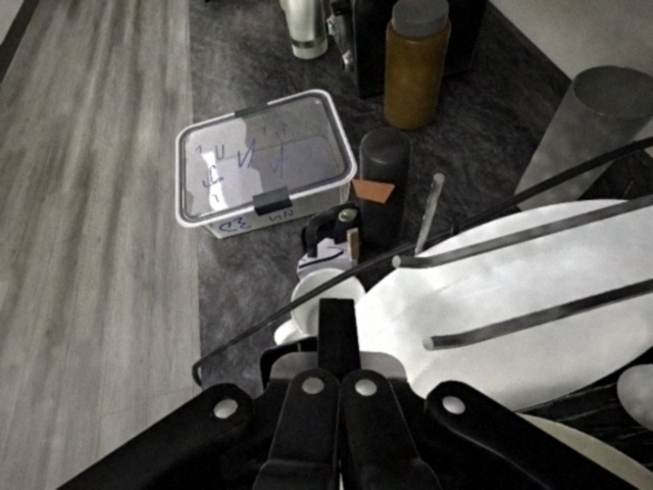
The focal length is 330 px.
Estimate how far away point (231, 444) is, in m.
0.07
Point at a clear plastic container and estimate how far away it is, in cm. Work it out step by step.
Location: (231, 182)
Edge pixels: (175, 190), (347, 142)
Size in pixels = √((347 − 175)² + (190 − 142)²) = 179 px
Actual size ≈ 27.0 cm
Distance from the camera = focal length × actual size ÷ size in pixels = 330 × 27.0 ÷ 179 = 49.8 cm
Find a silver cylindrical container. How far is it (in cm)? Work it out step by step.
Location: (309, 25)
Edge pixels: (288, 30), (325, 26)
Size in pixels = √((325 − 288)² + (30 − 26)²) = 37 px
Actual size ≈ 7.9 cm
Distance from the camera = focal length × actual size ÷ size in pixels = 330 × 7.9 ÷ 37 = 70.5 cm
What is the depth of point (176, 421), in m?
0.07
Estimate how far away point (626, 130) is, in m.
0.34
